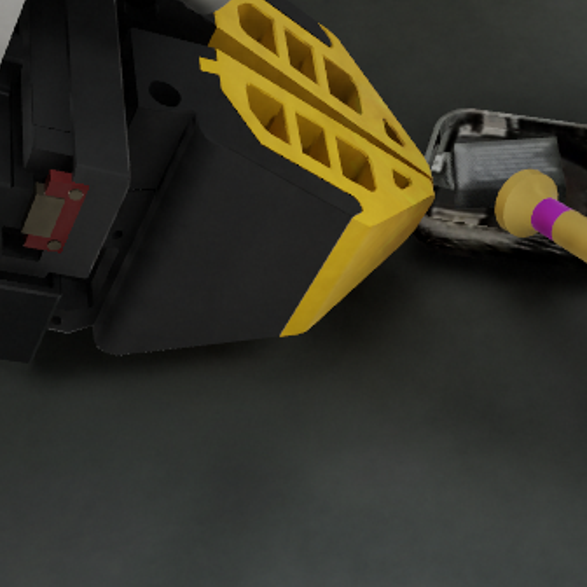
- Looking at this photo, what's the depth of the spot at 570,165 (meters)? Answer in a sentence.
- The spot at 570,165 appears at a camera distance of 0.343 m.
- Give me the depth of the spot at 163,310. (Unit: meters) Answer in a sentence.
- The spot at 163,310 is at a depth of 0.295 m.
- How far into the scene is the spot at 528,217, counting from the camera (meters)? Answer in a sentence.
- The range from the camera to the spot at 528,217 is 0.311 m.
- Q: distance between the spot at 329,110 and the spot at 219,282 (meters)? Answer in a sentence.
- The Euclidean distance from the spot at 329,110 to the spot at 219,282 measures 0.041 m.
